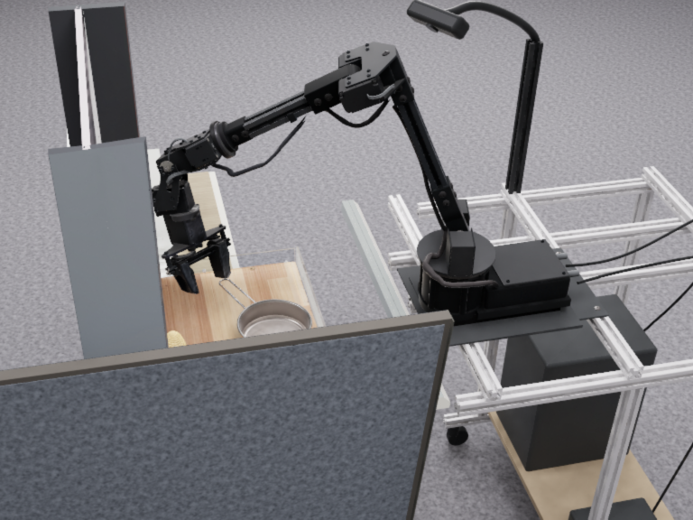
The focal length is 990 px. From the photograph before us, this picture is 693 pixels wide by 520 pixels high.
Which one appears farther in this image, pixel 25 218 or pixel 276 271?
pixel 25 218

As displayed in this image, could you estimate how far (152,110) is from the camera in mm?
3075

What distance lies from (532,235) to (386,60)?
519mm

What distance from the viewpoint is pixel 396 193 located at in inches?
107.11

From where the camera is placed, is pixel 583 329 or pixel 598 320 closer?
pixel 598 320

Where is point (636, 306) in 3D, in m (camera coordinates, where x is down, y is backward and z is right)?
(0.110, -2.346, 0.686)

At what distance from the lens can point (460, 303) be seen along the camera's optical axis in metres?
1.304

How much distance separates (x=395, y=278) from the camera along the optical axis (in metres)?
2.409

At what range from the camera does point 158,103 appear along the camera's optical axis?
311.5cm

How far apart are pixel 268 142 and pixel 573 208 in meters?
0.907

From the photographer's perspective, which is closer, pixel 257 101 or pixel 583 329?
pixel 583 329

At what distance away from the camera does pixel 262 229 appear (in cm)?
256.3

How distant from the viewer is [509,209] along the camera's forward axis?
5.401 feet

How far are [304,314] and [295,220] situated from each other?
1307 mm

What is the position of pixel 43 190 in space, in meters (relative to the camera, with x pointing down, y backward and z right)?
(-0.189, -2.686, -0.828)

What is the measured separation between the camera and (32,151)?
9.372 ft

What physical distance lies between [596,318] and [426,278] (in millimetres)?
247

